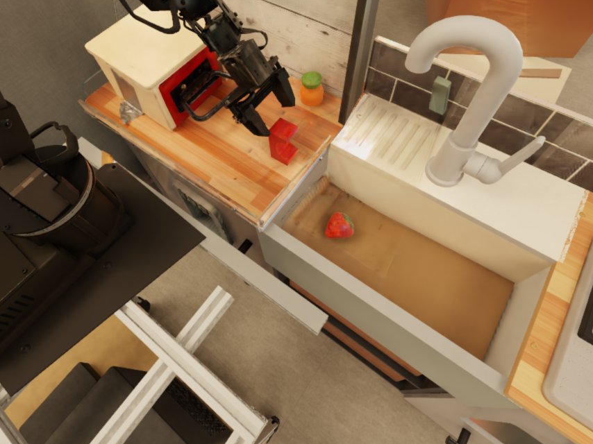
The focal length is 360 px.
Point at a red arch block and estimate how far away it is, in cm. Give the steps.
Pixel: (287, 150)
Opposite edges: (282, 118), (284, 164)
Span in pixels = √((284 - 282)² + (164 - 118)²) = 46 px
Real span ≈ 6.8 cm
Distance = focal length × real span / span in pixels = 360 × 6.8 / 46 = 53.2 cm
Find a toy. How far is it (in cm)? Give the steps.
Pixel: (308, 98)
Opposite edges: (311, 70), (311, 106)
Span in pixels = 106 - 70 = 36 px
Real span ≈ 5.4 cm
Distance = focal length × real span / span in pixels = 360 × 5.4 / 36 = 54.0 cm
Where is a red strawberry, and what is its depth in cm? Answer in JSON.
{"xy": [339, 230], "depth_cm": 53.6}
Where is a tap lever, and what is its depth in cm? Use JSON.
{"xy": [496, 171], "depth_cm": 42.5}
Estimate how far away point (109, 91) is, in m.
0.62
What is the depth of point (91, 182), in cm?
34.5
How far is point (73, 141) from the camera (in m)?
0.35
